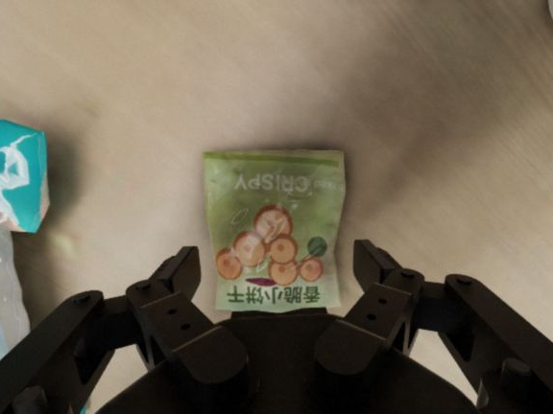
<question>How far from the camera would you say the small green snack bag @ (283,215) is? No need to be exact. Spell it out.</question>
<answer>sixteen centimetres</answer>
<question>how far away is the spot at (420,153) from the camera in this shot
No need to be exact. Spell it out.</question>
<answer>eighteen centimetres</answer>
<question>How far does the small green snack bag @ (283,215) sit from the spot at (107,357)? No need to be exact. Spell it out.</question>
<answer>ten centimetres</answer>
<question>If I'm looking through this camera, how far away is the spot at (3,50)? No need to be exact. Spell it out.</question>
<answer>sixteen centimetres</answer>
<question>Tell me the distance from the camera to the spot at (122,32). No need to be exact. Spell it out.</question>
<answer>sixteen centimetres</answer>
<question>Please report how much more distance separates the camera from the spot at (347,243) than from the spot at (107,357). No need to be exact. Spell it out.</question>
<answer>ten centimetres</answer>
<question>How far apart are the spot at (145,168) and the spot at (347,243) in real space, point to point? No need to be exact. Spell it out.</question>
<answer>fifteen centimetres</answer>
